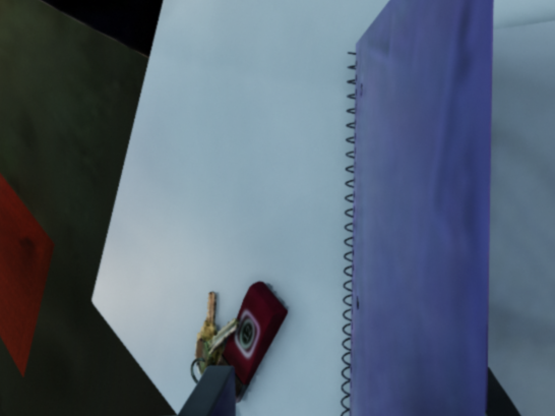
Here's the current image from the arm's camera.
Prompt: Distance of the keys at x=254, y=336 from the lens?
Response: Around 388 millimeters.

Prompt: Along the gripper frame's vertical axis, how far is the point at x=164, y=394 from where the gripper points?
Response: 119 millimeters down.

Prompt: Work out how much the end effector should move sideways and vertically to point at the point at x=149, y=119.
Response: 159 millimeters to the left; 95 millimeters up.

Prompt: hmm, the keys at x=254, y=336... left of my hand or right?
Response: Left.

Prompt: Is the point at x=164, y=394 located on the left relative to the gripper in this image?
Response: Yes.

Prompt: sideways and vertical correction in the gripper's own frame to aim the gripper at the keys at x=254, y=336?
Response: 59 millimeters to the left; 48 millimeters down.

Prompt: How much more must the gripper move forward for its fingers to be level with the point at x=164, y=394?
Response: Around 310 millimeters.

